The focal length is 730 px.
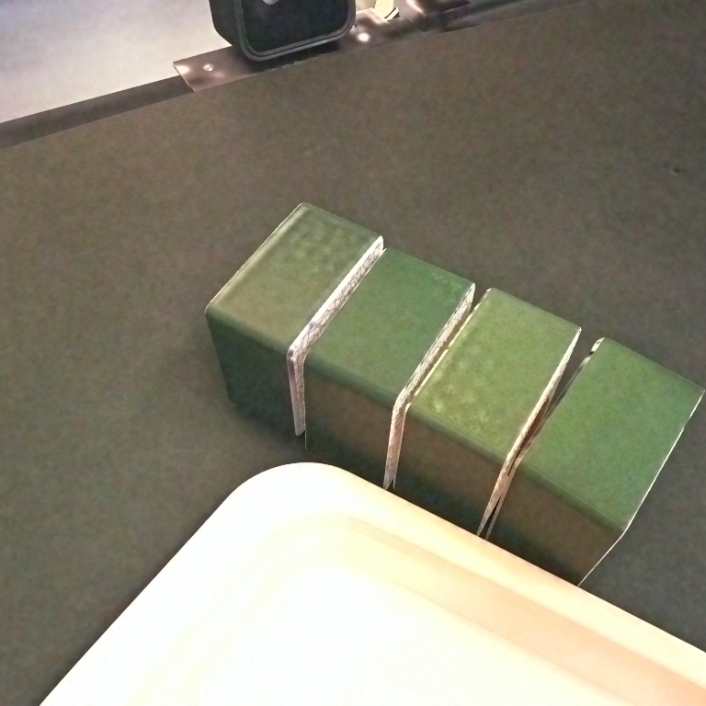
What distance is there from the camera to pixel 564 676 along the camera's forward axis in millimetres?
140

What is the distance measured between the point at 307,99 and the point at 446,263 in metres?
0.087

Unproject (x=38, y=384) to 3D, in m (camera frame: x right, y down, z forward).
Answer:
(-0.077, 0.008, 0.181)

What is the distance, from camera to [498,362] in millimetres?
141

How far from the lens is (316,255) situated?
0.514 feet

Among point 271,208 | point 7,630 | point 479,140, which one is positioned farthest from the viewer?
point 479,140

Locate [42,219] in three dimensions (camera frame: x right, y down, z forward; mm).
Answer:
(-91, -39, 215)

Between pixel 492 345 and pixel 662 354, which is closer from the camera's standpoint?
pixel 492 345

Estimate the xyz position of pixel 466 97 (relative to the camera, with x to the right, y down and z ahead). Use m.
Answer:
(0.040, -0.089, 0.257)

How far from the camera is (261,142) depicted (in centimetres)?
23.9

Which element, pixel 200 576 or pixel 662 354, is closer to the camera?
pixel 200 576

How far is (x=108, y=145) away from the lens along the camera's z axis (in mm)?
236

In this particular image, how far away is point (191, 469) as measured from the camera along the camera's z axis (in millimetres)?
168

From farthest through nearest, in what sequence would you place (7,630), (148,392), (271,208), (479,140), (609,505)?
1. (479,140)
2. (271,208)
3. (148,392)
4. (7,630)
5. (609,505)

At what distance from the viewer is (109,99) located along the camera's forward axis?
0.827 ft

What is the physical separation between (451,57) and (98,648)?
22.9 centimetres

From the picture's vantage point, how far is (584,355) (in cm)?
19.1

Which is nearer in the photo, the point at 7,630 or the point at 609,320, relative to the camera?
the point at 7,630

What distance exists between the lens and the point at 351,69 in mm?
264

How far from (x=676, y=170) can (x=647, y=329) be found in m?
0.071

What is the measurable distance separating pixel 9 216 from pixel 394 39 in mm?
153

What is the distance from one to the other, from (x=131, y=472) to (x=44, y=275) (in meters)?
0.069

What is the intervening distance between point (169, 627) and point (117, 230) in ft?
0.399
